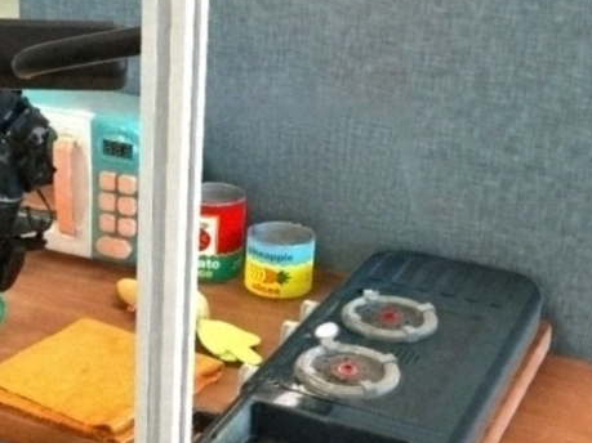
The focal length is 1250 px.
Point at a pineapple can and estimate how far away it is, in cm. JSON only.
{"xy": [281, 245], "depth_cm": 120.8}
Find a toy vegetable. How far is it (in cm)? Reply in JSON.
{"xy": [212, 334], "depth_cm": 111.4}
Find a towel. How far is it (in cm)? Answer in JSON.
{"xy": [56, 381], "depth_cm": 103.8}
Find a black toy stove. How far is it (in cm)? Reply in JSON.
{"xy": [409, 394], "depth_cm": 98.2}
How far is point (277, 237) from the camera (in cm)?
124.9
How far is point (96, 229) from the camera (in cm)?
126.1
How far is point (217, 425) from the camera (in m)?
0.918
